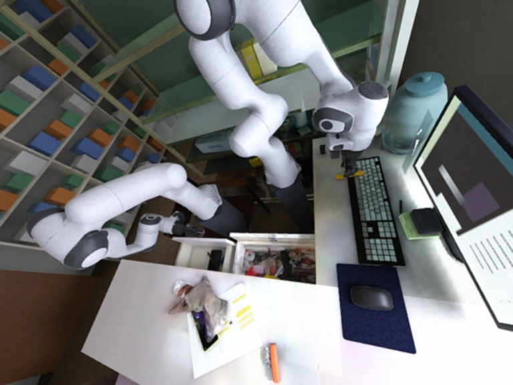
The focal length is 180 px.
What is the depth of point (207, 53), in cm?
43.8
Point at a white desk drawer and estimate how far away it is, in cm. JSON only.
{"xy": [306, 238], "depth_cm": 76.1}
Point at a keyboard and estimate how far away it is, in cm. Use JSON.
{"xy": [367, 192], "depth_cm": 69.0}
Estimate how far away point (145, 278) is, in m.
0.947
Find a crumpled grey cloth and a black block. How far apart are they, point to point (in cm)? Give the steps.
Crumpled grey cloth: pixel (204, 297), depth: about 73.5 cm
Black block: pixel (429, 223), depth: about 52.5 cm
Offset in the image plane: about 80.8 cm
Depth offset = 73.5 - 52.5 = 21.0 cm
Total distance = sqrt(offset in the image plane^2 + depth offset^2) = sqrt(80.8^2 + 21.0^2) = 83.5 cm
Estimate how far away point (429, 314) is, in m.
0.490
